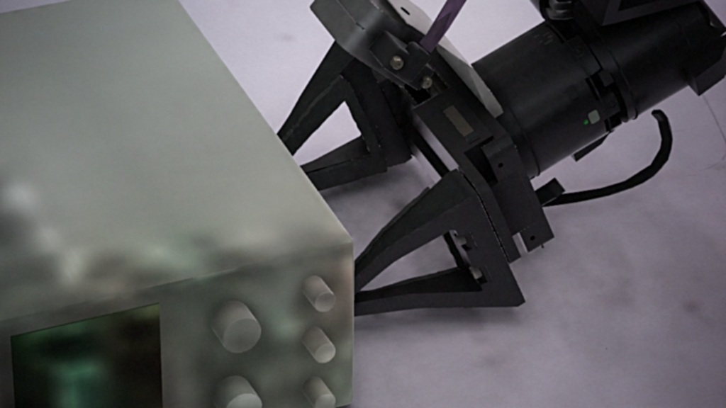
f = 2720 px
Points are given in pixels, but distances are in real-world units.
- distance pixel [116, 376] and pixel [456, 156]
Spell it out.
- Eighteen centimetres.
- How far from the camera would you say pixel [551, 163] is? Spell it out.
- One hundred nineteen centimetres.
- What's the depth to pixel [433, 227]? Spell it out.
- One hundred thirteen centimetres.
- How far back from the lens is pixel [247, 163]? Spell it out.
- One hundred eleven centimetres.
- Estimate how far from the lens pixel [456, 156] is. Spell it out.
- One hundred fourteen centimetres.
- What's the camera depth reading for pixel [239, 122]? Spell it out.
- One hundred fourteen centimetres.
- Between pixel [433, 227] and pixel [160, 82], what's the distance? Spell it out.
- Fourteen centimetres.
- Tell me how far into the scene pixel [116, 376] sits, measured from the camera. Spell it out.
- One hundred six centimetres.
